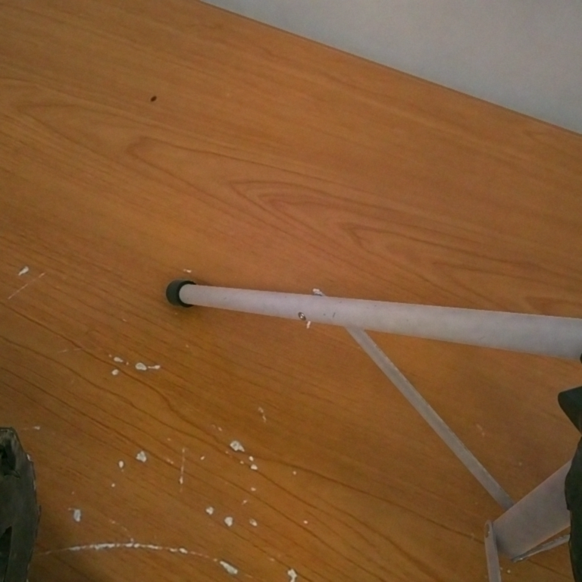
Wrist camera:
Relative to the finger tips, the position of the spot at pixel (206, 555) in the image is lower.
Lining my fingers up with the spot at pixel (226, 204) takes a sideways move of 5.2 centimetres to the left.
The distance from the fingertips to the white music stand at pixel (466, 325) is 13.2 centimetres.
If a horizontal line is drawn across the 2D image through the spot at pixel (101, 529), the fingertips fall above it.
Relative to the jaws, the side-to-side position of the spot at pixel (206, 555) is 4.8 centimetres to the left.
